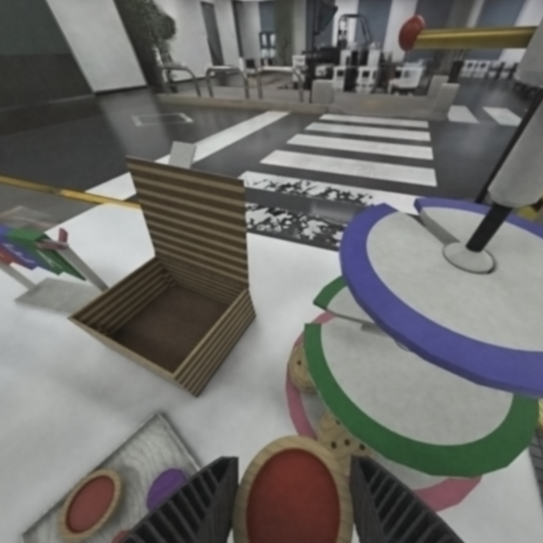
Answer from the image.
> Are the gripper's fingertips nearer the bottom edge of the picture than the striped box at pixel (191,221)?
yes
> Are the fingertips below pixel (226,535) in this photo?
no
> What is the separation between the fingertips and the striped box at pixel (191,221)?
about 12.5 inches
